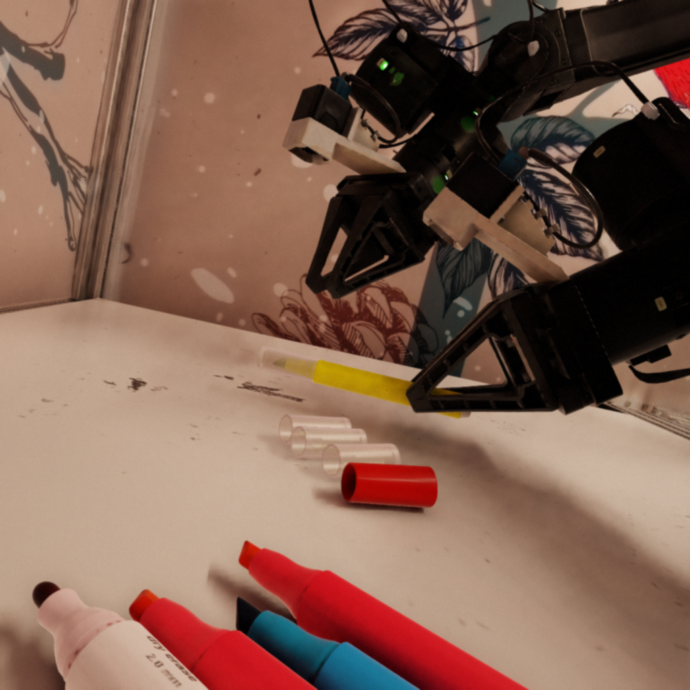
distance camera the yellow pen seen at x=366, y=381
In meters, please.
Answer: That's 0.320 meters.
In terms of distance to the camera, which is greater: the red pen cap seen at x=364, y=476 or pixel x=605, y=356?
Answer: Looks like pixel x=605, y=356.
Work out how far pixel x=518, y=407 is from the camera's viewpoint. In meters, please.
Answer: I'd estimate 0.297 meters.
Checking: how far is pixel x=91, y=13 from my camera right now? In meters, please.
Answer: It's about 0.563 meters away.
